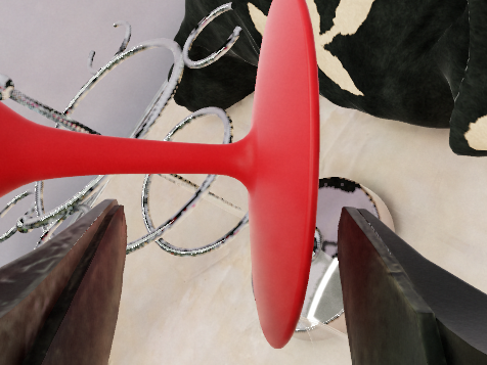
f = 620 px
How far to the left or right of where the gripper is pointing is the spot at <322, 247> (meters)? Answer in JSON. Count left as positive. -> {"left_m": -0.061}
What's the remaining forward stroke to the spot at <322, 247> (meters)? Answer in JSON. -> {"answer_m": 0.178}
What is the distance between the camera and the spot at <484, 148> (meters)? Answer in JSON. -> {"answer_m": 0.388}
